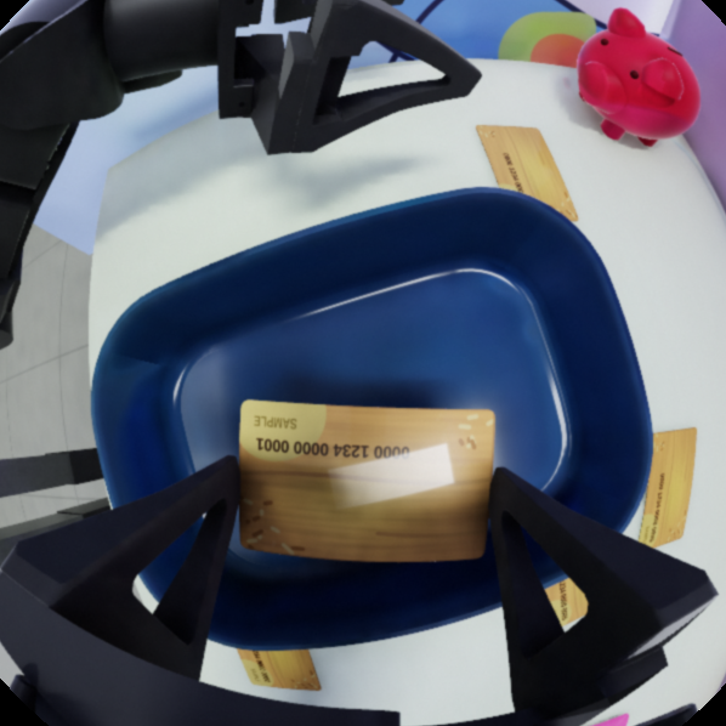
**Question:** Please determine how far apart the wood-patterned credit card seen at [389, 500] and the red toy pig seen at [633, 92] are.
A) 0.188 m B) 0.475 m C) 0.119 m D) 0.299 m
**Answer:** D)

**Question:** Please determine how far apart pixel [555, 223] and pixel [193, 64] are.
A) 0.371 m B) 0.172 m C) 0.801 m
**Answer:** B)

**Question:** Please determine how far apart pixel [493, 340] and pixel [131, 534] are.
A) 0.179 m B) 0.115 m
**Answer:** A)

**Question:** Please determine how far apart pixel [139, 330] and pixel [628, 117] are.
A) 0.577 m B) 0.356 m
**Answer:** B)

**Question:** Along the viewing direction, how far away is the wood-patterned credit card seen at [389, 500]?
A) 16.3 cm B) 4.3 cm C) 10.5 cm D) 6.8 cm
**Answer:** C)

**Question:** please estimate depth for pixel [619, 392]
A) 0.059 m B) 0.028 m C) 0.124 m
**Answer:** C)

